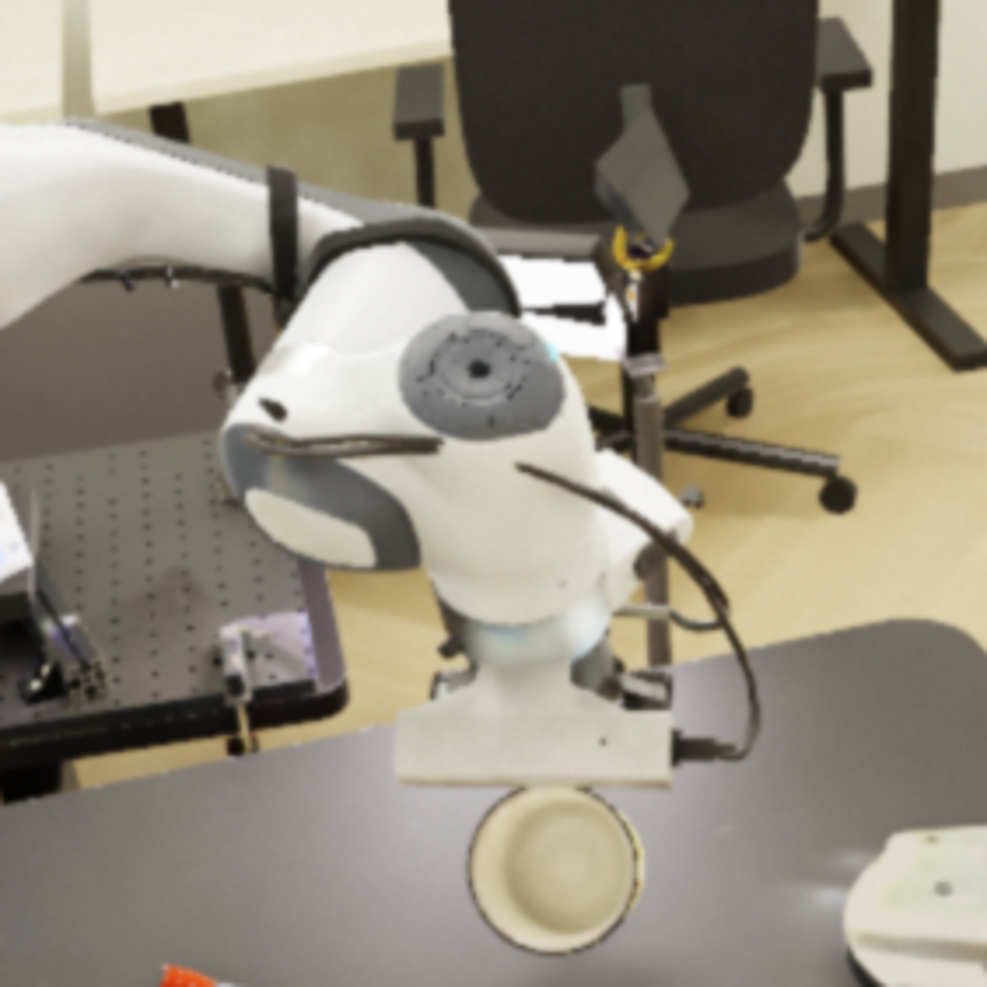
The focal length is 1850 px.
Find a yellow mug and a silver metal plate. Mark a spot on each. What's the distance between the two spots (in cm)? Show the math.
Yellow mug: pixel (544, 897), depth ≈ 110.0 cm
Silver metal plate: pixel (953, 946), depth ≈ 106.7 cm
Offset across the image ≈ 23.4 cm
Depth offset = 110.0 − 106.7 = 3.3 cm
Straight-line distance = √(offset across the image² + depth offset²) = √(23.4² + 3.3²) = 23.6 cm
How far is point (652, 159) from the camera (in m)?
1.20
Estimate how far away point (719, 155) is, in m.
2.45
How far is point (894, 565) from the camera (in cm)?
275.4
